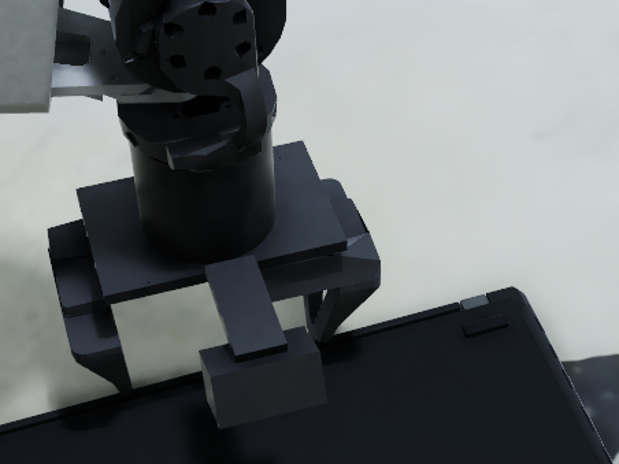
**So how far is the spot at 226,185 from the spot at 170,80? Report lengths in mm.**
59 mm.

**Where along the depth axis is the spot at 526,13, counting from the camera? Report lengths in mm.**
815 mm.

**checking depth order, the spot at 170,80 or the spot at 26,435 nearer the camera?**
The spot at 170,80.

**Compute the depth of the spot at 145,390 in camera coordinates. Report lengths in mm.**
634 mm.

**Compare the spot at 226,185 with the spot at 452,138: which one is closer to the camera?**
The spot at 226,185.

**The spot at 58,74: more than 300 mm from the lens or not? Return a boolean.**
True

